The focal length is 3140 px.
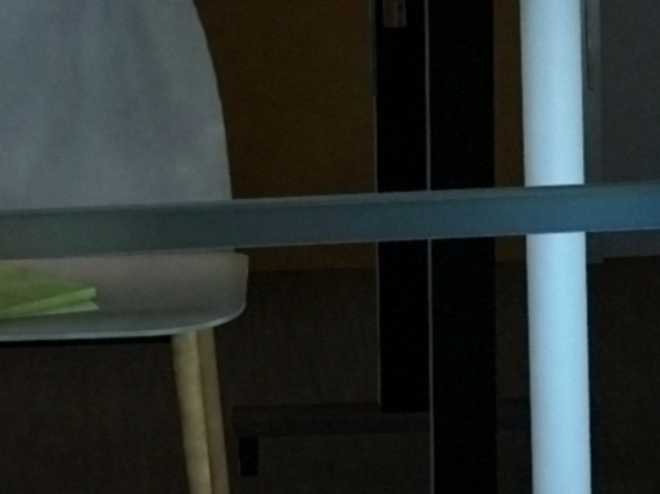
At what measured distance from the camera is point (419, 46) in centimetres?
452.1

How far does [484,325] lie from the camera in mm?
3716

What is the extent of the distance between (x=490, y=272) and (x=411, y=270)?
35.12 inches

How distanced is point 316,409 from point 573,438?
167.5 centimetres

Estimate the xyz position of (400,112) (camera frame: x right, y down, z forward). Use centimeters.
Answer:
(10.2, -19.5, 454.0)

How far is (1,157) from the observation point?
420.4cm

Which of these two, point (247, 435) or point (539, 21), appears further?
point (247, 435)

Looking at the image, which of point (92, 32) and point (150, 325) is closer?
point (150, 325)

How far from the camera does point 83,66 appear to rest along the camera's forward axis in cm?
420.7

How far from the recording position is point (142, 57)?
419.5 cm

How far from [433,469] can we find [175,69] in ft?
2.406

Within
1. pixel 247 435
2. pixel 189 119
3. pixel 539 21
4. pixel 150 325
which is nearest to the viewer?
pixel 539 21

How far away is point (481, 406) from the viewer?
3737 millimetres

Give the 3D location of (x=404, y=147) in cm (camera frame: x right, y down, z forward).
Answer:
(10.7, -14.4, 455.1)

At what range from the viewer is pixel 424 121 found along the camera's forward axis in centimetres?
454.5

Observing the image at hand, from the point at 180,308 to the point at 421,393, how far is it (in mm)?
797

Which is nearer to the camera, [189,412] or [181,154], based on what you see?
[189,412]

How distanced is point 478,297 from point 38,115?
791mm

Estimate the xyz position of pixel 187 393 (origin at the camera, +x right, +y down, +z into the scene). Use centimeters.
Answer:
(-17.4, 18.0, 384.1)

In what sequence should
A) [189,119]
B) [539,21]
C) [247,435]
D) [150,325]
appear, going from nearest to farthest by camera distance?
[539,21]
[150,325]
[189,119]
[247,435]

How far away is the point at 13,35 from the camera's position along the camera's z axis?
4195 millimetres

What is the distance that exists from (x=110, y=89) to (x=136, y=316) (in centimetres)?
44.1

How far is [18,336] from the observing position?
3.813 metres
